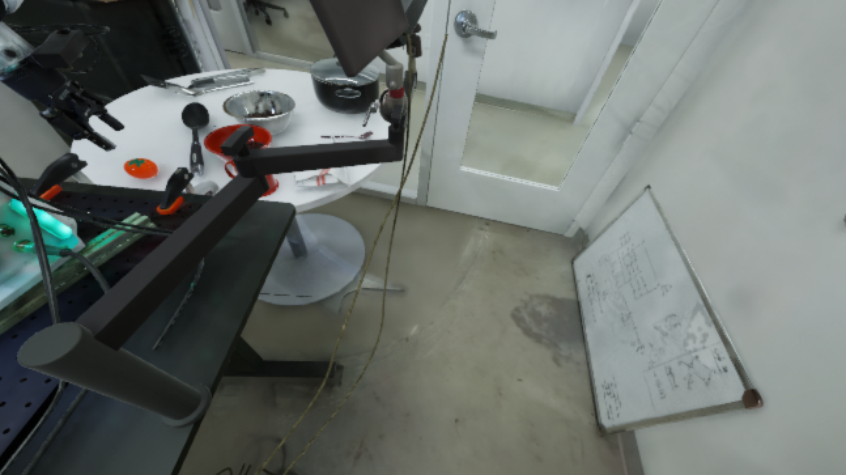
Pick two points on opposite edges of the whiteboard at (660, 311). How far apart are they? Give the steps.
True size ≈ 90.9 cm
Edges: (639, 192), (680, 421)
Size in pixels = √((680 − 639)² + (421 − 192)²) = 233 px
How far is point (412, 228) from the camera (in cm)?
175.3
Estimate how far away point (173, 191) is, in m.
0.538
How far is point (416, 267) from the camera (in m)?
1.569
